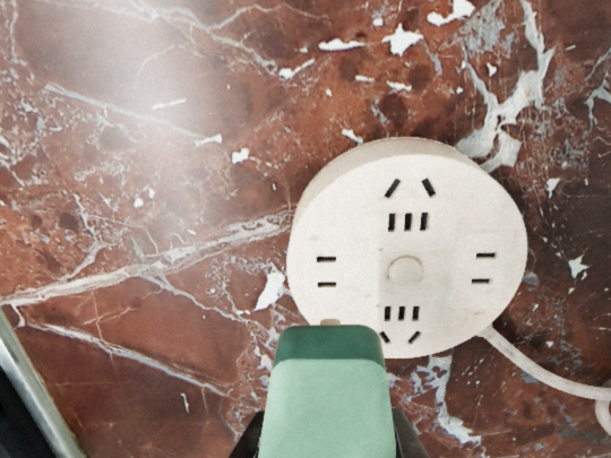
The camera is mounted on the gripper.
From this vantage point, how far off is the beige round power strip cord near [514, 353]?
A. 37.5 cm
B. 73.5 cm
C. 9.7 cm
D. 19.1 cm
=> D. 19.1 cm
From this vantage point, how far off is point [457, 279]?
A. 28.2 cm
B. 8.9 cm
C. 5.0 cm
D. 15.8 cm
=> D. 15.8 cm
From this vantage point, how far off is point [444, 105]?
A. 15.5 cm
B. 8.0 cm
=> A. 15.5 cm
From this vantage point, how far off is point [189, 77]?
A. 29.2 cm
B. 15.6 cm
=> B. 15.6 cm
From this vantage point, how far off is point [282, 352]?
A. 8.9 cm
B. 4.2 cm
=> A. 8.9 cm
From this vantage point, how far off is point [5, 425]?
A. 13.0 cm
B. 23.6 cm
C. 77.2 cm
D. 42.6 cm
=> B. 23.6 cm
Where along the depth axis is point [18, 89], counting from the camera?
A. 9.5 cm
B. 16.2 cm
=> B. 16.2 cm
